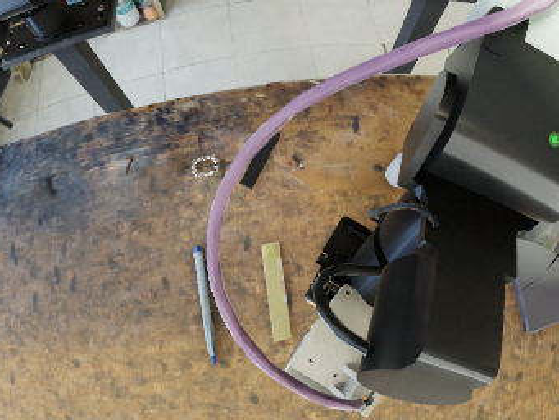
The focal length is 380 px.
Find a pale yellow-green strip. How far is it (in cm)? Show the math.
Pixel: (276, 310)
Edge pixels: (269, 243), (282, 339)
Size in the image = sqrt((282 - 269)**2 + (339 - 243)**2) = 97 px
True size ~ 10.4 cm
Depth = focal length * true size / size in the image = 380 * 10.4 / 97 = 40.7 cm
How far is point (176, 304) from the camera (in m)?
0.408
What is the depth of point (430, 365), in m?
0.133
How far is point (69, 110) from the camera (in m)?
1.338
